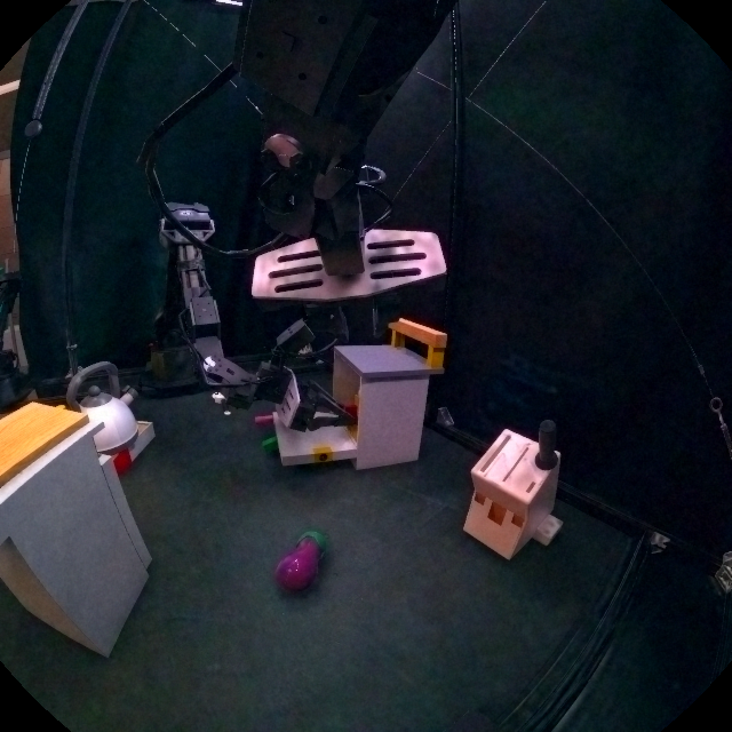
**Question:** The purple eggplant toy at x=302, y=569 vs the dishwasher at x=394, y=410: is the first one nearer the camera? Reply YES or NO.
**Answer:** YES

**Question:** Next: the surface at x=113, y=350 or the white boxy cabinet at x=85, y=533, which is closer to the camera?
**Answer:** The white boxy cabinet at x=85, y=533

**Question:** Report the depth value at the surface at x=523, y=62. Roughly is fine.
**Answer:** 13 inches

